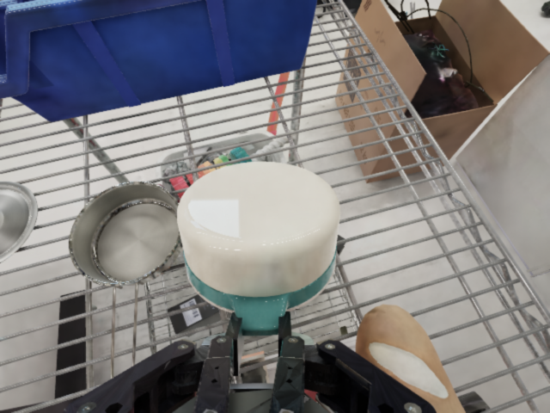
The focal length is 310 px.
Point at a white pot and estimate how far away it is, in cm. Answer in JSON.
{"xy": [280, 235], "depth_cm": 18.9}
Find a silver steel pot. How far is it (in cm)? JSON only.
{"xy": [107, 250], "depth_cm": 29.1}
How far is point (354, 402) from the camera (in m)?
0.132
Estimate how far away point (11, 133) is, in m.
1.266
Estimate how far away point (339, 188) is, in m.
1.144
